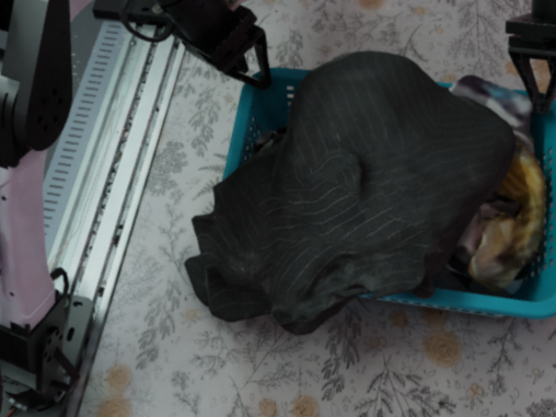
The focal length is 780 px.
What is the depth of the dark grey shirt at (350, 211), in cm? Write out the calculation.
True span ≈ 22.1 cm
Opposite edges: (256, 153), (441, 268)
Span in pixels = √((441 - 256)² + (268 - 153)²) = 218 px
Distance from the camera = focal length · true span / span in pixels = 780 · 22.1 / 218 = 79.1 cm
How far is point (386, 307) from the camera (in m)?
0.853
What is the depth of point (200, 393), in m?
0.829
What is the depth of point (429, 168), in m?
0.736
